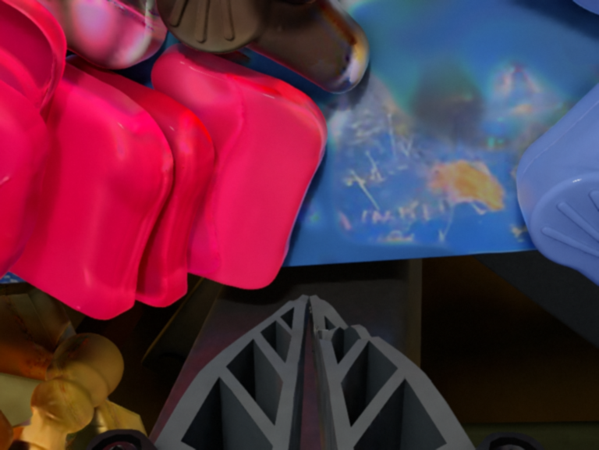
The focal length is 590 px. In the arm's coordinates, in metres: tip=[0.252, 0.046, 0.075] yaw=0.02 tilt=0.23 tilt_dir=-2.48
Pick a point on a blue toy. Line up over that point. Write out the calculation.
Blue toy: at (593, 101)
Where the gripper would land: (366, 86)
Error right in the image ≈ 0.087 m
Error up in the image ≈ 0.005 m (as if seen from straight overhead; perspective puts the point's pixel below the landing spot)
Image right, in the arm's axes = (cos(yaw), sin(yaw)) = (cos(0.02), sin(0.02)) = (1.000, 0.020)
Image up, in the arm's axes = (-sin(yaw), cos(yaw)) = (-0.020, 1.000)
Move = error right × image right + error up × image up = 0.087 × (1.000, 0.020) + 0.005 × (-0.020, 1.000) = (0.087, 0.007) m
Target = tip + move = (0.252, 0.046) + (0.087, 0.007) = (0.339, 0.053) m
Distance to move = √(0.087² + 0.007²) = 0.087 m
Lined up to begin with (within 0.02 m)? 0.087 ≥ 0.02, so no
